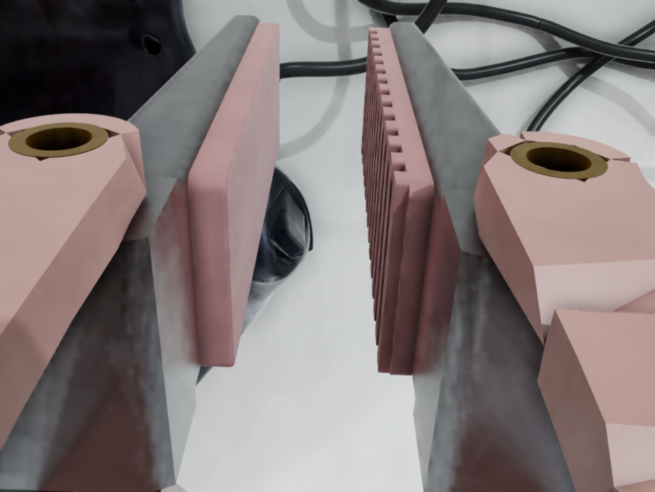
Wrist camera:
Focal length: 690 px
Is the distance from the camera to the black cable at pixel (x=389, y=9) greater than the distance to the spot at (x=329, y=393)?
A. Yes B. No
B. No
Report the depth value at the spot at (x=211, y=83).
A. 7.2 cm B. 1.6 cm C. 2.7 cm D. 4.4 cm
A. 7.2 cm
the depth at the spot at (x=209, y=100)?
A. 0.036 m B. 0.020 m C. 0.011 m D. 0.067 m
D. 0.067 m
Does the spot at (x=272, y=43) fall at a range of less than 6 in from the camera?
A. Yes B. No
A. Yes
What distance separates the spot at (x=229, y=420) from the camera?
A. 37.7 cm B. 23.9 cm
B. 23.9 cm
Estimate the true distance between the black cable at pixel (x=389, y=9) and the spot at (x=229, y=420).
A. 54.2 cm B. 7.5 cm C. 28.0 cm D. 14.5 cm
D. 14.5 cm
